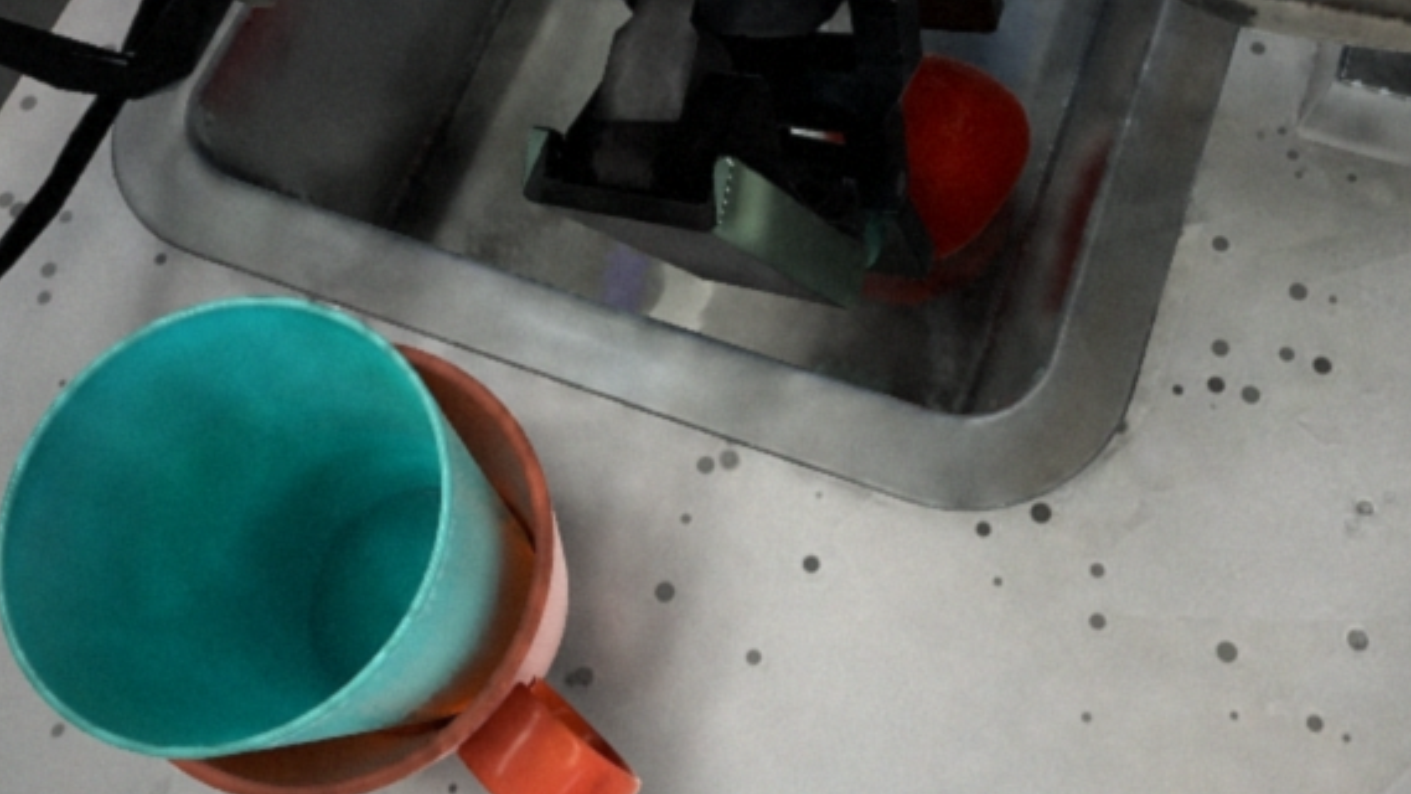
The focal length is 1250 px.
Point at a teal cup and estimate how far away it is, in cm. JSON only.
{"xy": [231, 544], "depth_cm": 17.1}
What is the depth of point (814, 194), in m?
0.216
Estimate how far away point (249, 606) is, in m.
0.175
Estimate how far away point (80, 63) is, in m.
0.117
